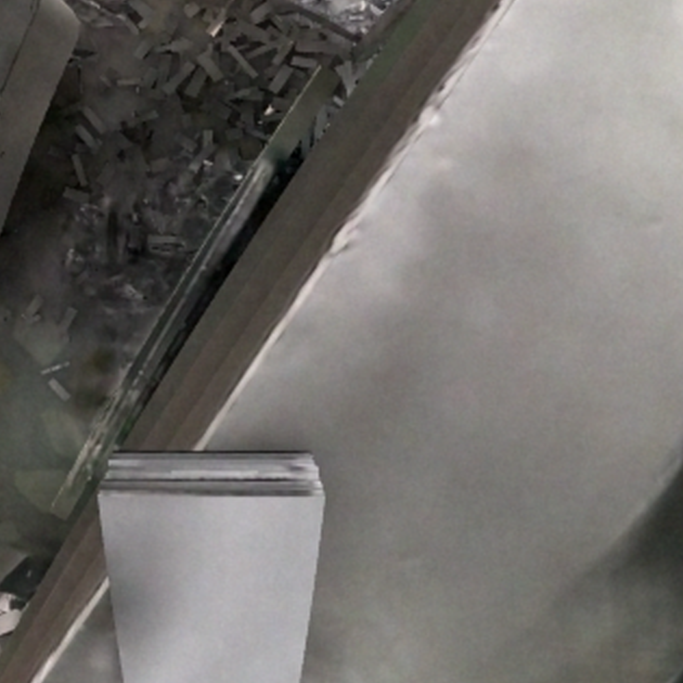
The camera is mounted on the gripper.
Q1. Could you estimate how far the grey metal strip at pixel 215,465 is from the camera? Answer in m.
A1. 0.099

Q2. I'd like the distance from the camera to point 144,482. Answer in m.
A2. 0.089

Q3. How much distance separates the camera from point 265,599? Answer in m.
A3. 0.096

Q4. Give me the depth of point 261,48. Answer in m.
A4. 0.745

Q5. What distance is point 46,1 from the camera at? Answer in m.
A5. 0.500

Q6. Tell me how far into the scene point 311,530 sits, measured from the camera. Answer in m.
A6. 0.093

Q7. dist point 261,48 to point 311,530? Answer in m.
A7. 0.788

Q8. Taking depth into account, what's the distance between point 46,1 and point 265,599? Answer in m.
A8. 0.639

